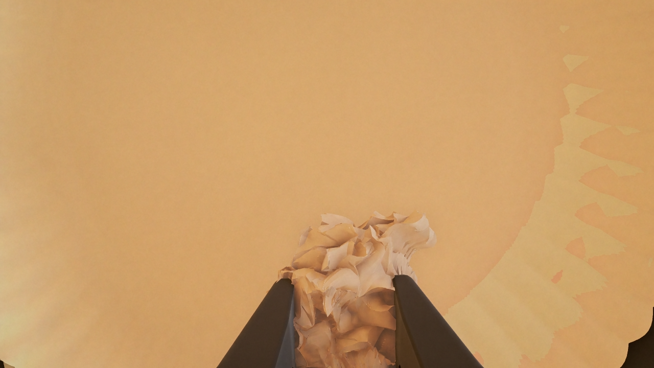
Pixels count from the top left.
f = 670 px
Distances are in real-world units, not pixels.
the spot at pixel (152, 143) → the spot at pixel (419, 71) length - 0.072 m
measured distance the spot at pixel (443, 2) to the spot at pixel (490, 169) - 0.043 m
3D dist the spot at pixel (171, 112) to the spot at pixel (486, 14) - 0.084 m
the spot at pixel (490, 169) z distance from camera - 0.169 m
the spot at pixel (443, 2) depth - 0.167 m
